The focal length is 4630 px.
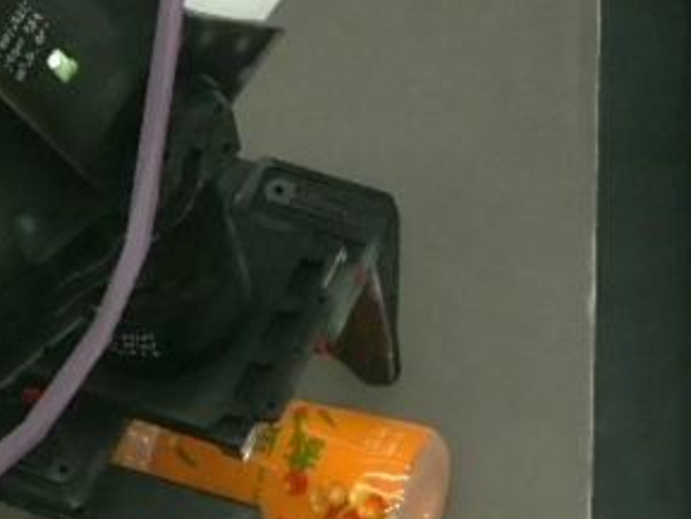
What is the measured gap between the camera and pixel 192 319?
143.7 cm

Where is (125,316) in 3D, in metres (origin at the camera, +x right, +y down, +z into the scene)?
(-0.068, 0.018, 1.428)

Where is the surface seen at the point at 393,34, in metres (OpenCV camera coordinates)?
(0.017, -0.081, 1.658)

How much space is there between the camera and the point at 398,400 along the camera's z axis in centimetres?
158.4

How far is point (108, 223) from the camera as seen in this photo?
1.381 metres

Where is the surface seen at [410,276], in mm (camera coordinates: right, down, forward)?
(22, 6, 1609)

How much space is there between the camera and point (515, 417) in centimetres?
158.1

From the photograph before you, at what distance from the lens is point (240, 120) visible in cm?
163.9

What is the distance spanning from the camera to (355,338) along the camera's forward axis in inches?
60.82

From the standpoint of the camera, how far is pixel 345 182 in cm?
151.1

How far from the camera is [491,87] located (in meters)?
1.647

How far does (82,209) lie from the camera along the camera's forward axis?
135.4cm

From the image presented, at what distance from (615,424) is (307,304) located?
6.89 inches

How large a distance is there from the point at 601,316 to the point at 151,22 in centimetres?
37.1

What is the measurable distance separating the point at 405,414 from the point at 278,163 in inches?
4.48
